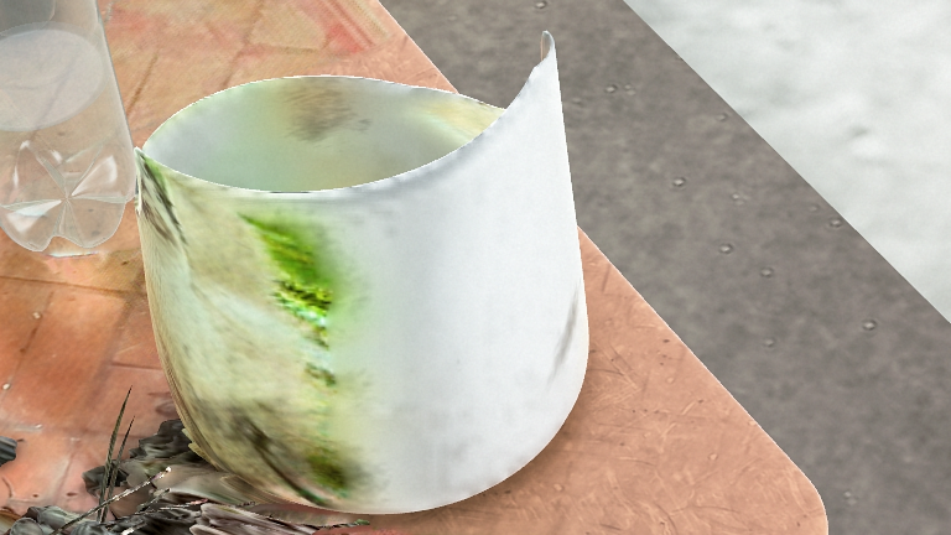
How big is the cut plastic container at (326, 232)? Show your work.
True size ≈ 22.6 cm
Edge pixels: (337, 75), (400, 512)
Size in the image = √((400 − 337)² + (512 − 75)²) = 442 px
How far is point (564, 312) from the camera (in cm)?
152.5
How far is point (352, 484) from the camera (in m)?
1.528
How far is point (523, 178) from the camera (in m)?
1.434
